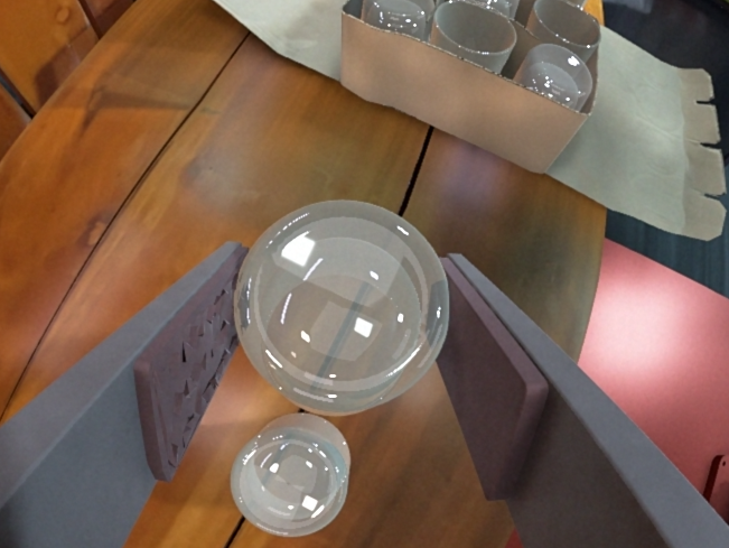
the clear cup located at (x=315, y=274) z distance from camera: 8.0 centimetres
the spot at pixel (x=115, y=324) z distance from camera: 21.1 centimetres
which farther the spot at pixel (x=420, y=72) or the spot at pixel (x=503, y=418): the spot at pixel (x=420, y=72)
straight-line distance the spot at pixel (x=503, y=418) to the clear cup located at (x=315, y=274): 4.4 centimetres
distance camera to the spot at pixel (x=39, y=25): 21.0 centimetres
